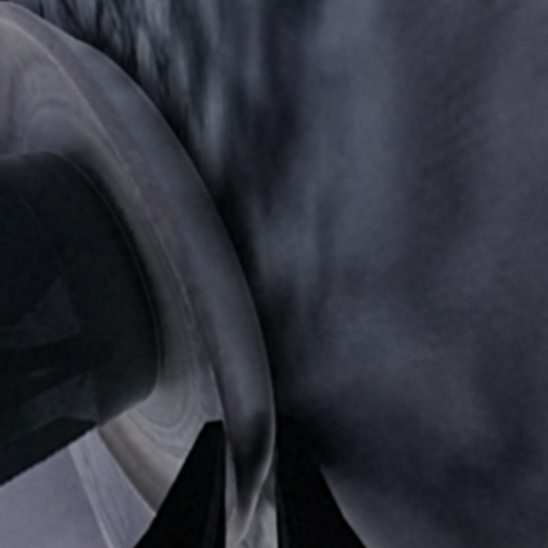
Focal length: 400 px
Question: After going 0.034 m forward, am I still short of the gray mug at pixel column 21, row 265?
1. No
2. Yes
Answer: 1.

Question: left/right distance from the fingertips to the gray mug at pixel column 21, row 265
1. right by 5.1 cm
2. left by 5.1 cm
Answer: 2.

